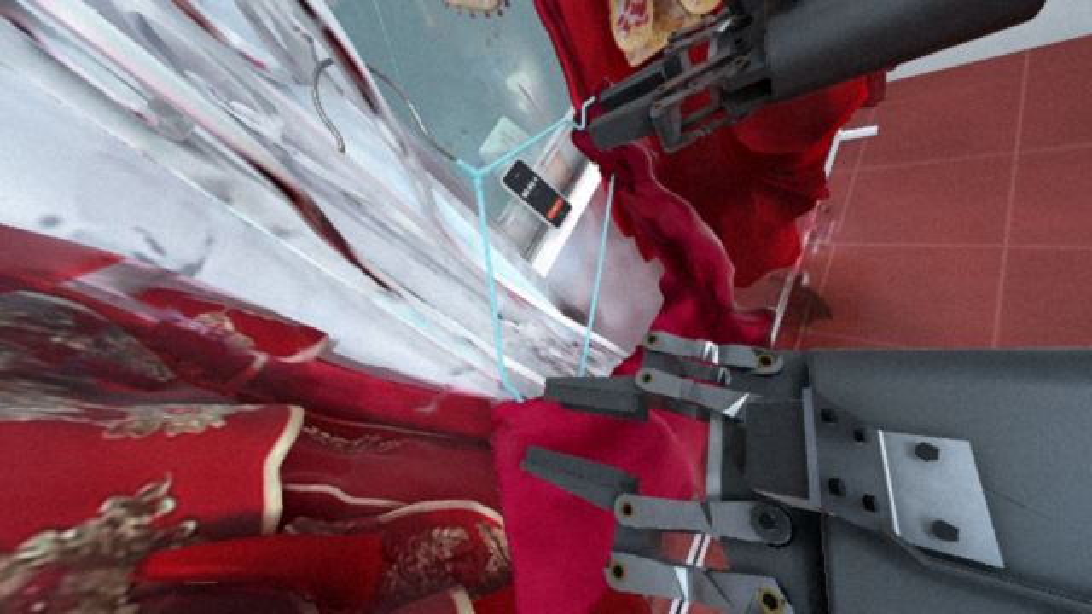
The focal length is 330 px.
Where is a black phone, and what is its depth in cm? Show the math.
Location: (545, 207)
Opposite edges: (507, 169), (566, 219)
Size in pixels = √((566 - 507)² + (219 - 169)²) = 77 px
Real size ≈ 16.9 cm
Depth = focal length × real size / size in pixels = 330 × 16.9 / 77 = 72.4 cm
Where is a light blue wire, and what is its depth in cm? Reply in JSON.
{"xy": [476, 174], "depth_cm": 18.8}
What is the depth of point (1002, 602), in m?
0.072
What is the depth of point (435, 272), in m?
0.457
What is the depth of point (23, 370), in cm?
16.6
